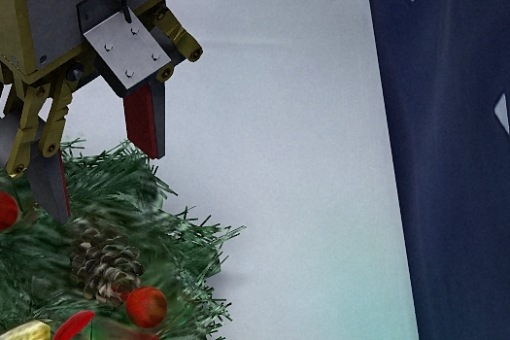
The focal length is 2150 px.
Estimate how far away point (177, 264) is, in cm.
120.3
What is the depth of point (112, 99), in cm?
134.2
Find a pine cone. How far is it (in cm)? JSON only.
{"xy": [97, 268], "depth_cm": 117.3}
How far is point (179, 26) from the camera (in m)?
1.061
